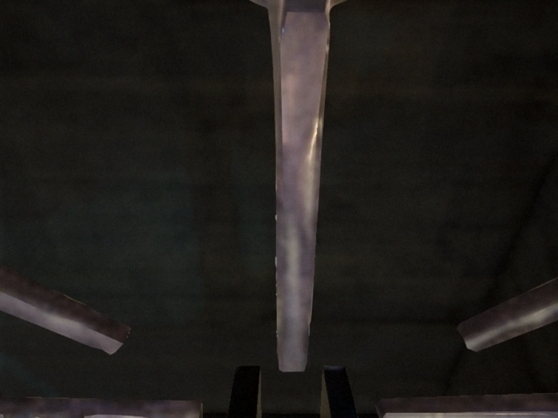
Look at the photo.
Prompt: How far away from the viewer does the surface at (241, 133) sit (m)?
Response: The distance between the camera and the surface at (241, 133) comes out to 0.205 m.

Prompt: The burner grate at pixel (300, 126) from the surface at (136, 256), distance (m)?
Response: Measured in 3D, the distance from the burner grate at pixel (300, 126) to the surface at (136, 256) is 0.211 m.

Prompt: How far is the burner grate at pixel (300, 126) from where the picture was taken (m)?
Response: Relative to the camera, the burner grate at pixel (300, 126) sits at a depth of 0.061 m.

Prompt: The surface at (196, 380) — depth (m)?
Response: The surface at (196, 380) lies at roughly 0.325 m from the camera.

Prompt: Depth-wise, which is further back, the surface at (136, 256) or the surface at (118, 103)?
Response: Of the surface at (136, 256) and the surface at (118, 103), the camera is farther from the surface at (136, 256).

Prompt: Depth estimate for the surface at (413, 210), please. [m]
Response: The surface at (413, 210) lies at roughly 0.234 m from the camera.

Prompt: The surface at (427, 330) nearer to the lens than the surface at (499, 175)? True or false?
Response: false

